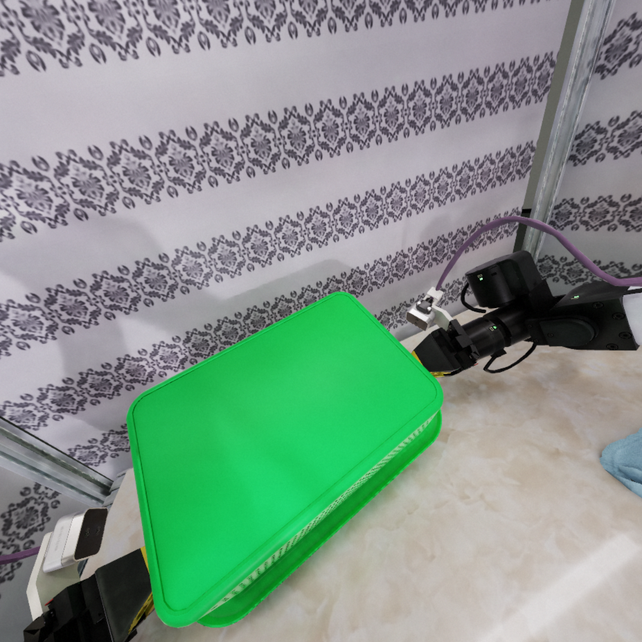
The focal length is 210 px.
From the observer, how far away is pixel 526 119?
474mm

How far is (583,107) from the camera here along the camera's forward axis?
44.2 centimetres

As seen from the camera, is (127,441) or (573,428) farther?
(127,441)

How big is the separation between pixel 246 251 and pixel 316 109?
0.799ft

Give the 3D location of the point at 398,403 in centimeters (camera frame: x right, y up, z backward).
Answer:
(8.5, -9.1, -21.7)

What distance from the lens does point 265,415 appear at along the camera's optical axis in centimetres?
21.5

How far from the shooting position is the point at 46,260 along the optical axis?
30.2 centimetres

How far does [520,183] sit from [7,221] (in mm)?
956

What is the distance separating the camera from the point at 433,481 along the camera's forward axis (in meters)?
0.29

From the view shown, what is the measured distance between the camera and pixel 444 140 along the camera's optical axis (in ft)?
1.43

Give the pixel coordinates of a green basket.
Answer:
(203, 461)

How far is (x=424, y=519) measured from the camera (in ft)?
0.85

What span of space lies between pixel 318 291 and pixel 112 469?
0.60m

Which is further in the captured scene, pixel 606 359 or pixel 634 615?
pixel 606 359

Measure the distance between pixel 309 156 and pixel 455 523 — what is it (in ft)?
1.90

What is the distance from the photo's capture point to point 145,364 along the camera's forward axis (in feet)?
1.29

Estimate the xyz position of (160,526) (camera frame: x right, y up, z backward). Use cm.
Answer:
(-13.4, -17.4, -16.6)

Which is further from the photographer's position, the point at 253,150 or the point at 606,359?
the point at 606,359
